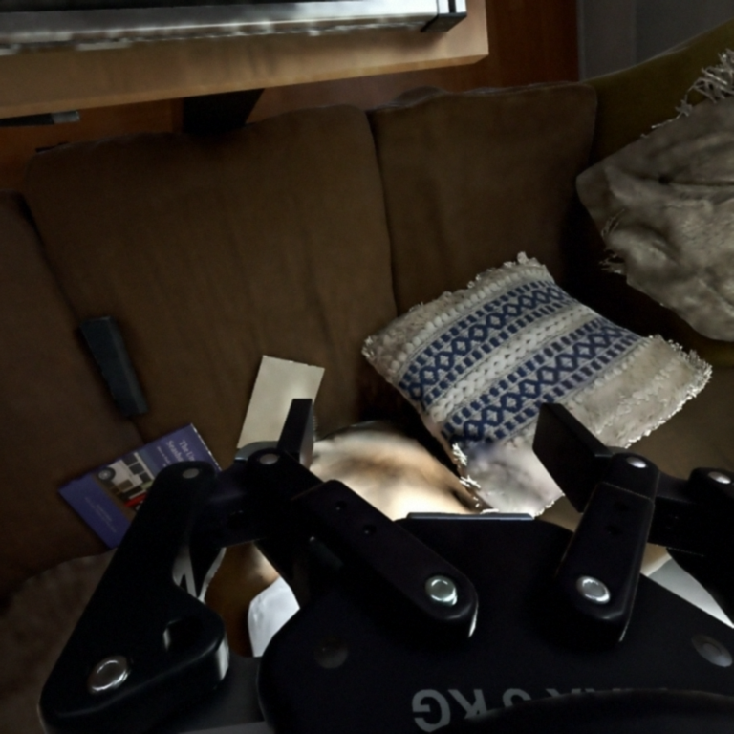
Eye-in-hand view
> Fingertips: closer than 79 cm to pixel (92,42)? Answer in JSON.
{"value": true}
